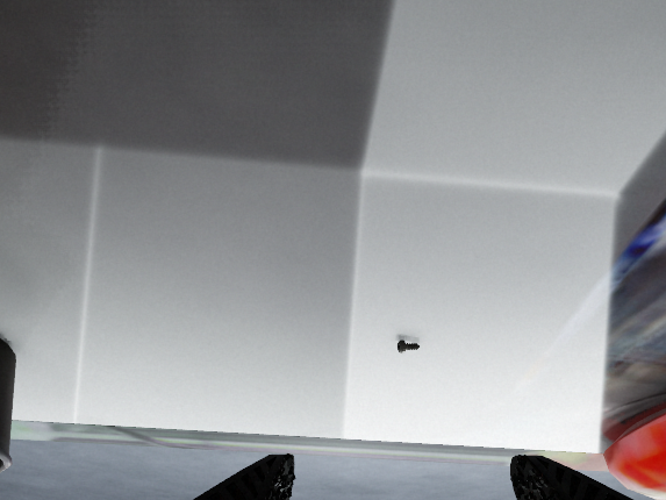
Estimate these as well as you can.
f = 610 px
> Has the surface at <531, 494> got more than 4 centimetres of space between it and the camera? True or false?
True
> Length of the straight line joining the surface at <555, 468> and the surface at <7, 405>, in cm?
Around 23.5 centimetres
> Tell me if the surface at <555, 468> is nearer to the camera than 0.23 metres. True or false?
True
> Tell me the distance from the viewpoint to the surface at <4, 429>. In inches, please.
Around 9.9 inches
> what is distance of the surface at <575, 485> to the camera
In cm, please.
Around 10.1 centimetres
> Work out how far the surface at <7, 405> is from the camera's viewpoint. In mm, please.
Around 258 millimetres
